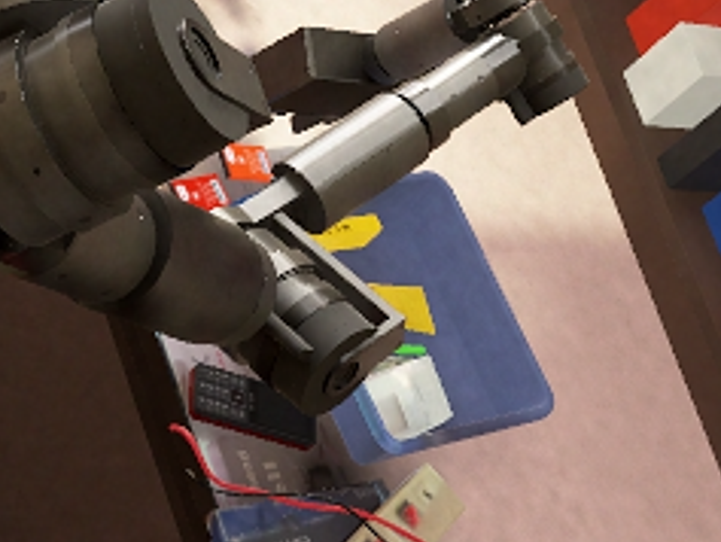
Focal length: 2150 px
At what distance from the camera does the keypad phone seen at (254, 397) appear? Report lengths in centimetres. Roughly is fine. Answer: 175 cm.
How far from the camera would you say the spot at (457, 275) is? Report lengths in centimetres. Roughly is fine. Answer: 193 cm.
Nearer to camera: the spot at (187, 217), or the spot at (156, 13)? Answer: The spot at (156, 13).
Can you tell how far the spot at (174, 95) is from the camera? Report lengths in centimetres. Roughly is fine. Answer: 104 cm.
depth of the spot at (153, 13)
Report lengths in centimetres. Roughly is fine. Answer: 105 cm.
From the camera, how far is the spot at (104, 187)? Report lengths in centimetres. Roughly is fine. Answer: 108 cm.
